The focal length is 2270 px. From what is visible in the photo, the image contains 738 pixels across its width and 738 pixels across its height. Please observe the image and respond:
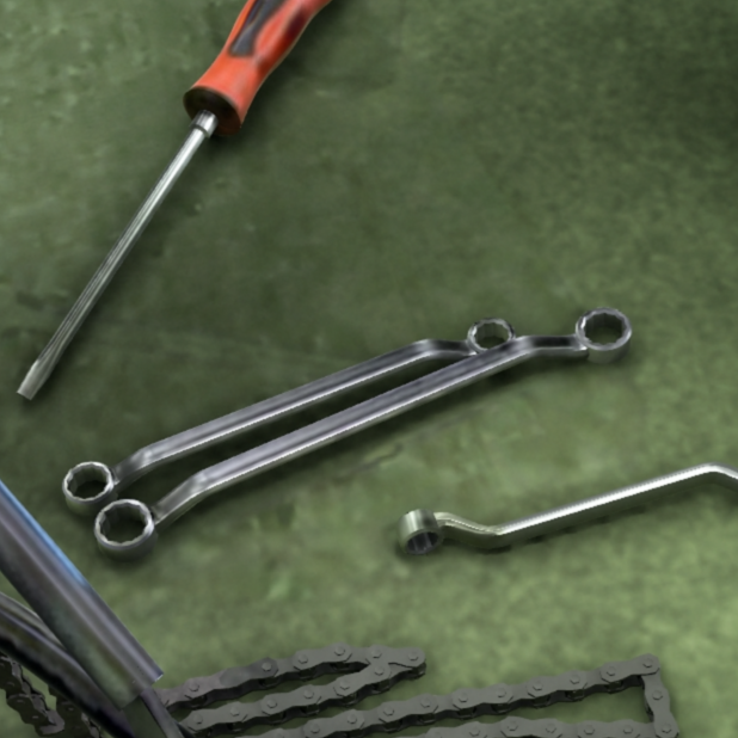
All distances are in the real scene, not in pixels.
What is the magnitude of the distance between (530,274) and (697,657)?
0.577 ft

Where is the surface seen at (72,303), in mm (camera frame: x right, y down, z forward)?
(-113, -25, 860)

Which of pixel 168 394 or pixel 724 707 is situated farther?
pixel 168 394

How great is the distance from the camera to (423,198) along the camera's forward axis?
2.889 ft

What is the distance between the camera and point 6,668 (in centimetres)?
69.4

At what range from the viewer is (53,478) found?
2.657 feet

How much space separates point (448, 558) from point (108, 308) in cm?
17.4

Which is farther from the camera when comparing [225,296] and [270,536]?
[225,296]

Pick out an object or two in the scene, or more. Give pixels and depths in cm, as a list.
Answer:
- orange screwdriver (225, 104): 89.0 cm
- thin ring spanner (417, 534): 76.5 cm
- bicycle chain (418, 714): 73.0 cm

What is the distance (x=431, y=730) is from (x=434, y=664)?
3.1cm

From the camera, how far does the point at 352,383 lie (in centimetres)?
80.9

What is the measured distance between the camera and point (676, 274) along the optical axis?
2.779ft

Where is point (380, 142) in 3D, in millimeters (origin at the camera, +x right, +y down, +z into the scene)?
(5, -90, 901)

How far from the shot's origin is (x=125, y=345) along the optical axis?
0.846 meters

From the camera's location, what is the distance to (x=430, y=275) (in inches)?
33.70

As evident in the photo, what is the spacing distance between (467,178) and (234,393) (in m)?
0.134

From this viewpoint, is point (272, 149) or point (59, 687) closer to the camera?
point (59, 687)

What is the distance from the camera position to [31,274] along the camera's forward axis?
87.1cm
